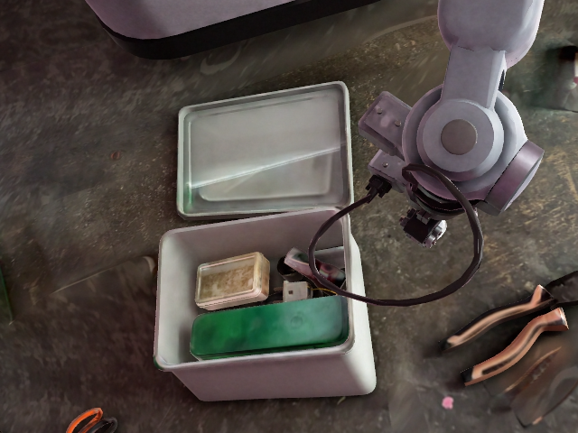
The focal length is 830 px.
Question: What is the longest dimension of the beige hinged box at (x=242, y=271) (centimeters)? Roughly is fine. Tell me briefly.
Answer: The longest visible dimension of the beige hinged box at (x=242, y=271) is 10 centimetres.

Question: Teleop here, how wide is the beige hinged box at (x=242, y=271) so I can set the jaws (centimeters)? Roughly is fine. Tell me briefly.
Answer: In reality, the beige hinged box at (x=242, y=271) is 6 centimetres wide.

